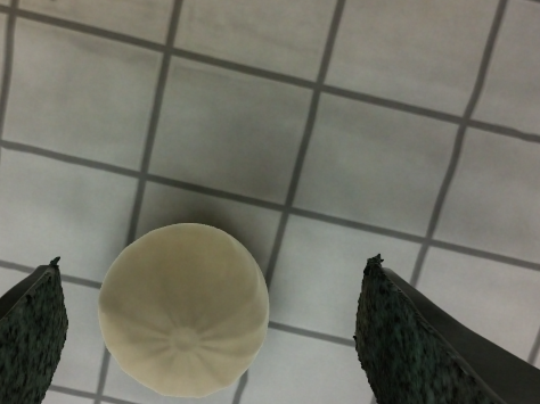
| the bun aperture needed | 48 millimetres. |
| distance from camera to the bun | 125 millimetres. |
